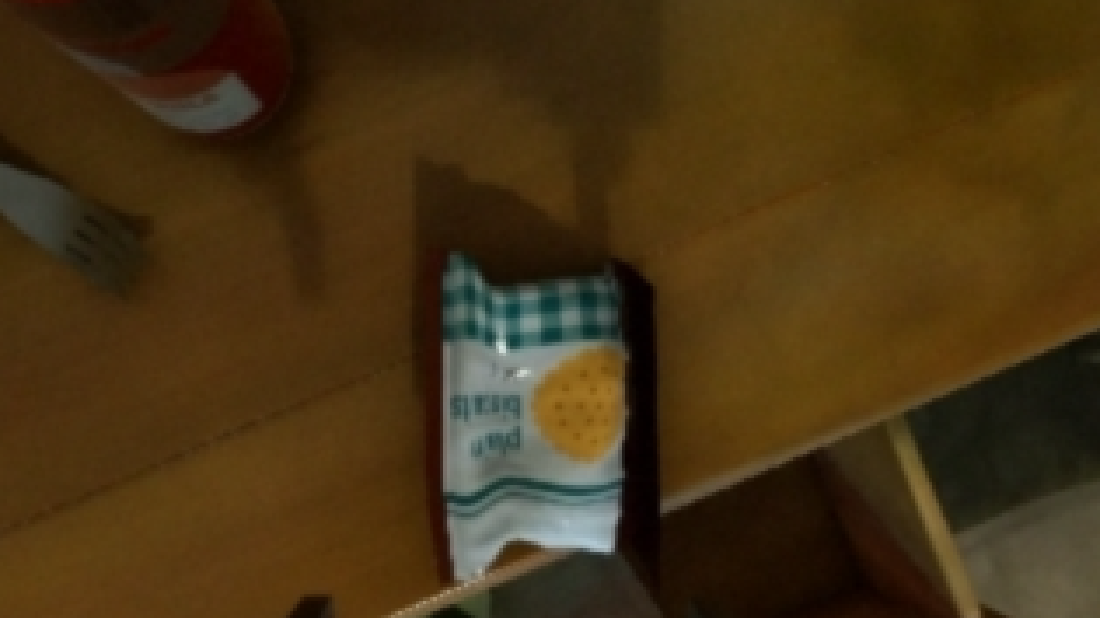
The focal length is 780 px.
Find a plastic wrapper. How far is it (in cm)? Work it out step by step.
Position in the image: (567, 392)
Edge pixels: (426, 418), (655, 418)
Apparent span = 655 − 426 = 229 px
True span ≈ 7.7 cm
Depth = focal length × true span ÷ apparent span = 780 × 7.7 ÷ 229 = 26.2 cm
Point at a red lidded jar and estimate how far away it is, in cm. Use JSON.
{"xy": [232, 50], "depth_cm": 20.9}
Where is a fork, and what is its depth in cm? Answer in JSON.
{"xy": [22, 190], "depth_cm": 25.7}
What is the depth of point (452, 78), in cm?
26.4
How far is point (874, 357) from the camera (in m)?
0.275
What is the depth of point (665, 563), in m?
0.530
